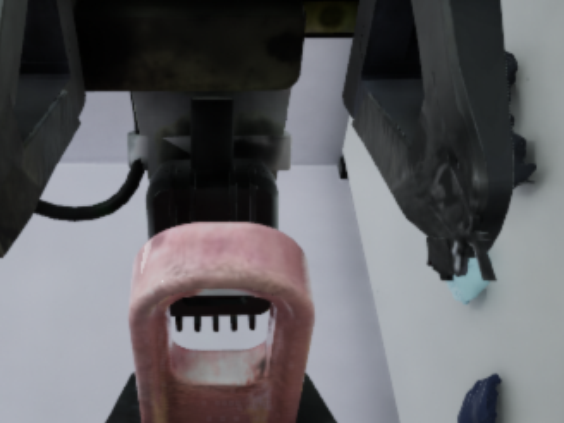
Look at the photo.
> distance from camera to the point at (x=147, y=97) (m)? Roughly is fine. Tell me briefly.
Along the camera's viewing axis, the point at (x=147, y=97) is 0.18 m out.
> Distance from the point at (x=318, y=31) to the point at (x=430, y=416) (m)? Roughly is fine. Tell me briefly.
distance from the point at (x=430, y=416) to the point at (x=318, y=31) is roughly 0.49 m
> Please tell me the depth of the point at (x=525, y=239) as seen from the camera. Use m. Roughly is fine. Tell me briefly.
The range from the camera to the point at (x=525, y=239) is 0.41 m.
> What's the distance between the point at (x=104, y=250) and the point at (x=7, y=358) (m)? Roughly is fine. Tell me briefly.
The point at (x=7, y=358) lies at a distance from the point at (x=104, y=250) of about 0.19 m.
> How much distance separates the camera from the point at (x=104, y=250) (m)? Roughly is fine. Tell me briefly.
The camera is separated from the point at (x=104, y=250) by 0.84 m.
